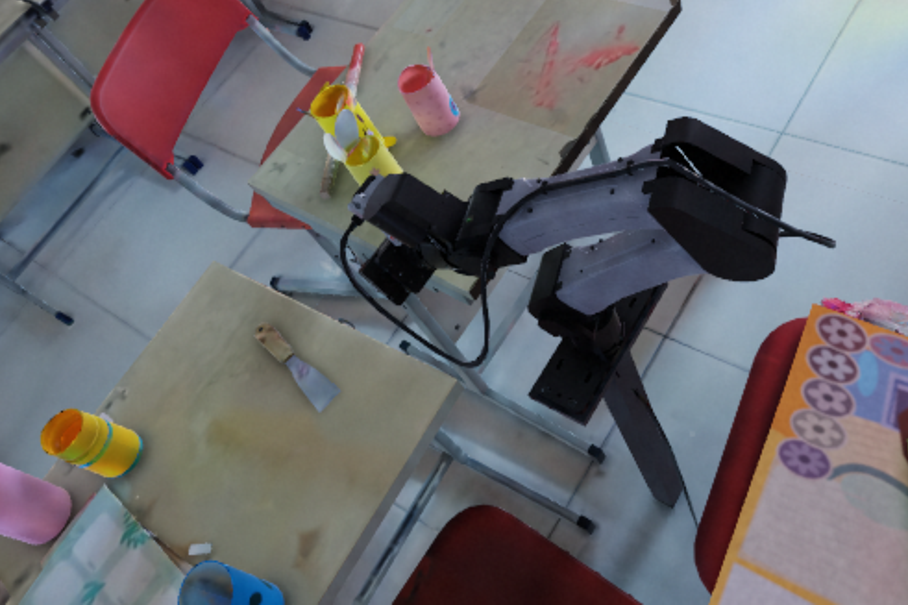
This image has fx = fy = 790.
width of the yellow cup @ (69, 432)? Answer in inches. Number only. 2.6
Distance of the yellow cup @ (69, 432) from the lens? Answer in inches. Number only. 41.9
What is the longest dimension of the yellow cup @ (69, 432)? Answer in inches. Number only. 5.0
